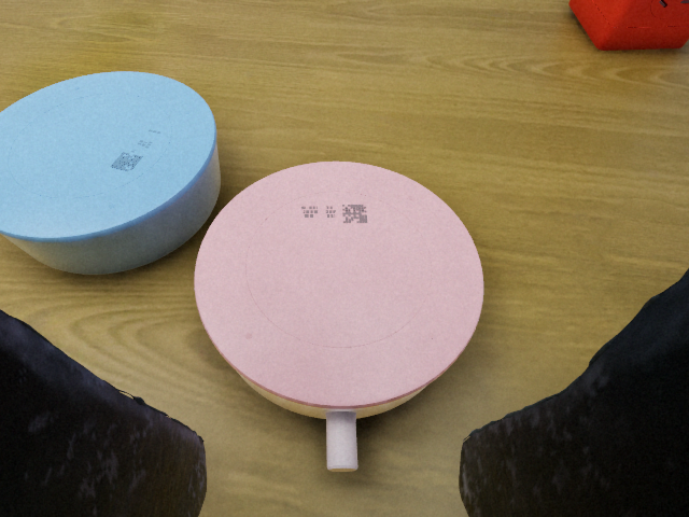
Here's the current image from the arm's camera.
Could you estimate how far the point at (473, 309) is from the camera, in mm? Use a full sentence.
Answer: From the lens, the point at (473, 309) is about 141 mm away.
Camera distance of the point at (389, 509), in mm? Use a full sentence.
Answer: Measured from the camera, the point at (389, 509) is 132 mm away.
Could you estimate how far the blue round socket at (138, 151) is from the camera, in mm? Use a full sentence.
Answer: The z-distance from the camera to the blue round socket at (138, 151) is 169 mm.
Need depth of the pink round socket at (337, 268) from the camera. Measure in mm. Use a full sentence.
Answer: Seen from the camera, the pink round socket at (337, 268) lies at a depth of 147 mm.
